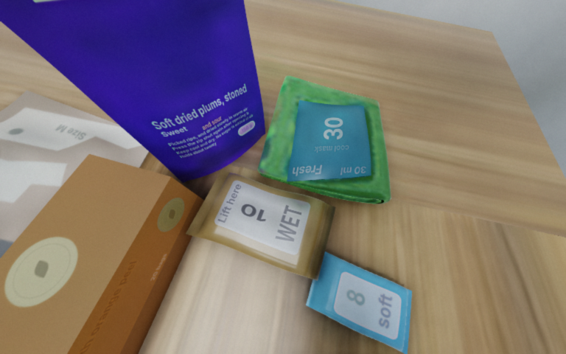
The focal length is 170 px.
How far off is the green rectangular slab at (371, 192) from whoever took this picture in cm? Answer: ~17.8 cm.
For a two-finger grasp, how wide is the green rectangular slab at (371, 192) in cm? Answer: ~14.3 cm.
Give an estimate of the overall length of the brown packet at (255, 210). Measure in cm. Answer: ~13.0 cm.
